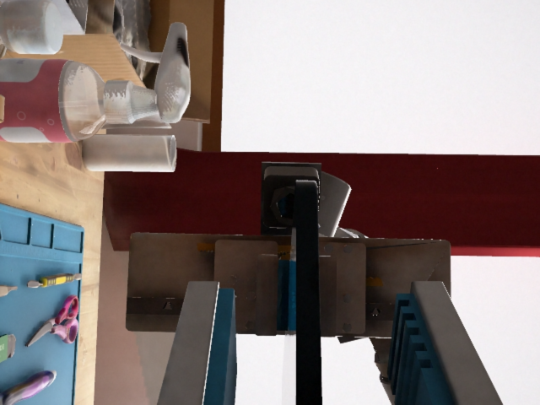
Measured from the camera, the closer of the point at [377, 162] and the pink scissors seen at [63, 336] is the pink scissors seen at [63, 336].
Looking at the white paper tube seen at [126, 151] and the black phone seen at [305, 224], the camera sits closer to the black phone.
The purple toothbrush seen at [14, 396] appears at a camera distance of 50.6 cm.
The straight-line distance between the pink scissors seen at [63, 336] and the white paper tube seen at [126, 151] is 22.7 cm.
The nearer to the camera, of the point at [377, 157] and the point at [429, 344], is the point at [429, 344].
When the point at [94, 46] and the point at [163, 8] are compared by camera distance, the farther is the point at [163, 8].
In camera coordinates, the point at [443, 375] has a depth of 9.2 cm.
